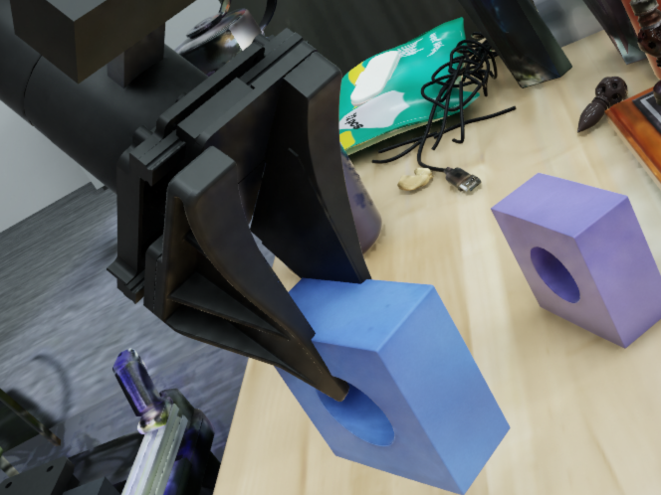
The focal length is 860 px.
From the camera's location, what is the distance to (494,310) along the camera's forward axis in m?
0.538

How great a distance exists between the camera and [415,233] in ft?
2.217

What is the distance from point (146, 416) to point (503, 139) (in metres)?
0.417

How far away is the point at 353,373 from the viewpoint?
1.036ft

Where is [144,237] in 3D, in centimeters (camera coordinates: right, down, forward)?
(-7.3, -0.4, 33.8)

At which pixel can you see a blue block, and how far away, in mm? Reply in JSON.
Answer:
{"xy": [408, 382], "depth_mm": 305}

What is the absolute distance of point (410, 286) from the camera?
318mm

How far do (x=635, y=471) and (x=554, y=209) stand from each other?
13.8 centimetres

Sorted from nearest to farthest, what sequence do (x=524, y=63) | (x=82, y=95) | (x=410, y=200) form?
1. (x=82, y=95)
2. (x=410, y=200)
3. (x=524, y=63)

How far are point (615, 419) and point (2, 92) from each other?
12.19 inches

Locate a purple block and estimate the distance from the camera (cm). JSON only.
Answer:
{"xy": [605, 255], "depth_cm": 42.9}

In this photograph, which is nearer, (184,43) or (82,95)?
(82,95)

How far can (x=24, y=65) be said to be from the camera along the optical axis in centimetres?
31.0

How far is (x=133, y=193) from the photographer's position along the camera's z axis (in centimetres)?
28.8

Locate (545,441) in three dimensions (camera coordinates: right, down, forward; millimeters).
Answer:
(106, 96, 425)

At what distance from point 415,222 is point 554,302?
0.215 m

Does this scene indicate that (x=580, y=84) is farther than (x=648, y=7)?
Yes

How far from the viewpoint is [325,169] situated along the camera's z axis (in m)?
0.317

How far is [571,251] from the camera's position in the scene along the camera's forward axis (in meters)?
0.431

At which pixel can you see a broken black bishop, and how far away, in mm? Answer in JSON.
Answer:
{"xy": [616, 88], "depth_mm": 665}
